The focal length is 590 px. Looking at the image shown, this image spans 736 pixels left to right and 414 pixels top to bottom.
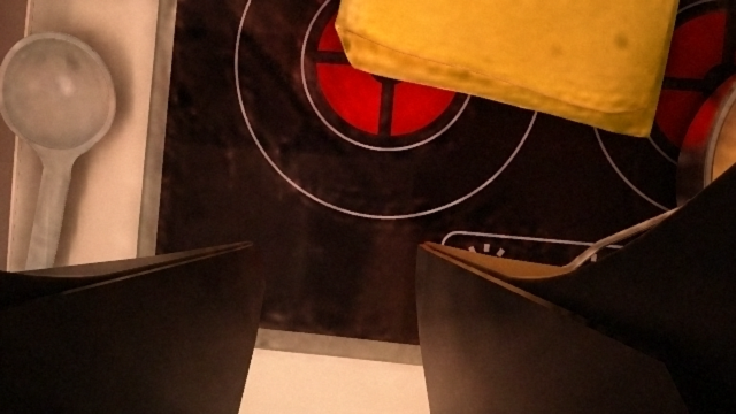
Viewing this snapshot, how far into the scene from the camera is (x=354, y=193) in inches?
8.08

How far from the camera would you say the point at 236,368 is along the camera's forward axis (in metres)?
0.096

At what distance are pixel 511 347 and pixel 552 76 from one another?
0.164m

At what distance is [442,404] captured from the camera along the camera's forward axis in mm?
86

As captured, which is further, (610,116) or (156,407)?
(610,116)

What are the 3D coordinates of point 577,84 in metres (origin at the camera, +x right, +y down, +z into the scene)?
(0.069, -0.040, 0.195)

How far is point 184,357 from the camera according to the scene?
0.072 m

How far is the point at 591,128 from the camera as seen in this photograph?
0.202 m

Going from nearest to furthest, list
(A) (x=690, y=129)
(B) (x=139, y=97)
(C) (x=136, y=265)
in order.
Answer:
(C) (x=136, y=265) → (A) (x=690, y=129) → (B) (x=139, y=97)

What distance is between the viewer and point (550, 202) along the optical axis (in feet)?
0.664

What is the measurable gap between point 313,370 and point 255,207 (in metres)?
0.062

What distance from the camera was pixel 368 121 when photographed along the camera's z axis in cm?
20.5

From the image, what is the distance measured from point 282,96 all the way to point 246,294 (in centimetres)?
11.8

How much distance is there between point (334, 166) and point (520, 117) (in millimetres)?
66

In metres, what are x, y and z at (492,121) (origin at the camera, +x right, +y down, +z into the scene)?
(0.043, -0.029, 0.203)

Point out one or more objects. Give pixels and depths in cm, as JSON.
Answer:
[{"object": "spoon", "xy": [77, 107], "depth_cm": 21.0}]

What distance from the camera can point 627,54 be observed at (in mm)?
194

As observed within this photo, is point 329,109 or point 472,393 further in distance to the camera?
point 329,109
